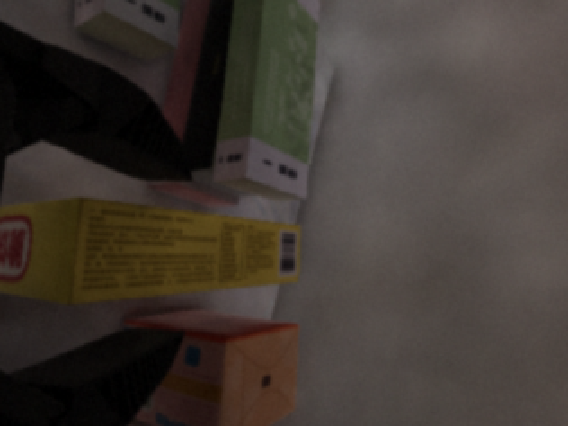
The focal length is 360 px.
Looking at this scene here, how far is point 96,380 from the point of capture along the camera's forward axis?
0.118m

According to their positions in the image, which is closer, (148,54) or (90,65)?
(90,65)

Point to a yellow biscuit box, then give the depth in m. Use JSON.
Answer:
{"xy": [204, 250], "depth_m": 0.201}

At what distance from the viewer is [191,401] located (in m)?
0.226

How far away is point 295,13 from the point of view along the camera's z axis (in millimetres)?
291

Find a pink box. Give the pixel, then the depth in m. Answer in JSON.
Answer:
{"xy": [177, 96], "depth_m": 0.308}

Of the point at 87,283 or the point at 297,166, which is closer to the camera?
the point at 87,283

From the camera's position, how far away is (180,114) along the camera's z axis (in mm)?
299

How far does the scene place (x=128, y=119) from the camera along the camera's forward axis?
132 mm

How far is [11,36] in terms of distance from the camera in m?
0.094

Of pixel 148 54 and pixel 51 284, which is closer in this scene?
pixel 51 284

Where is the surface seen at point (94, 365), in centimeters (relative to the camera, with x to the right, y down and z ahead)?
(-6.1, 5.0, 12.9)

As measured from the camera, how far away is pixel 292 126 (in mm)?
282

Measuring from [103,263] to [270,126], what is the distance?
14.6cm

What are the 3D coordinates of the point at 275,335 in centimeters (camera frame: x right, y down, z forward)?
(-0.3, 8.4, 25.4)

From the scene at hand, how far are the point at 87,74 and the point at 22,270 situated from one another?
108mm

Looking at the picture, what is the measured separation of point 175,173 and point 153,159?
17 millimetres

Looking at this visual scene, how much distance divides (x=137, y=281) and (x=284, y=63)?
0.193 m

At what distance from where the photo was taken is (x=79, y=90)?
0.111 meters
